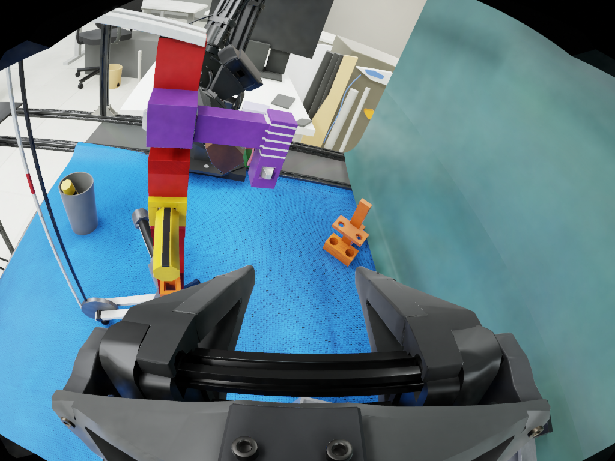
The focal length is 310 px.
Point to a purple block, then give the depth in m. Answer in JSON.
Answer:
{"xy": [265, 141], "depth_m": 0.196}

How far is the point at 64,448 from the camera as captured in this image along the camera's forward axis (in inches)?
8.86

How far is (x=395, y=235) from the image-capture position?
24.33 inches

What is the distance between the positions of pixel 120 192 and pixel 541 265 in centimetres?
70.5

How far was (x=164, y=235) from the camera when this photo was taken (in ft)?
0.641

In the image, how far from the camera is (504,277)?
0.346 m

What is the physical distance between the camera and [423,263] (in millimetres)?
520

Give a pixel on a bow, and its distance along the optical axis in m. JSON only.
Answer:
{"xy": [169, 183], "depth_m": 0.206}

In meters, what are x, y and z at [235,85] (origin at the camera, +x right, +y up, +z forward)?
(-0.110, 0.223, 0.431)

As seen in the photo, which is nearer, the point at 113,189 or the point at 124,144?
the point at 113,189

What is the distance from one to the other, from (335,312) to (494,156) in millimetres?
358

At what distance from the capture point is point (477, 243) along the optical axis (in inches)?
15.88

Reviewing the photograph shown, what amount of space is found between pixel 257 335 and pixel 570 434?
439 millimetres

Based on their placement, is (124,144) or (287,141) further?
(124,144)

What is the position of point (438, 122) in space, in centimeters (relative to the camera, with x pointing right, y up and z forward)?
(24.5, 20.3, 51.7)

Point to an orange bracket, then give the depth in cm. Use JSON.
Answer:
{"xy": [348, 230], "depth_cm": 53.7}

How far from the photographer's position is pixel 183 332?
0.082 meters

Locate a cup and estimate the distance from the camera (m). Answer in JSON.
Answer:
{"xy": [87, 221], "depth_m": 0.429}

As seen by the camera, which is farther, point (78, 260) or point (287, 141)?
point (78, 260)

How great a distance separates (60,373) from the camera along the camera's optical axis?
0.287m

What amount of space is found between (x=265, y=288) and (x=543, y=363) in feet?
1.388
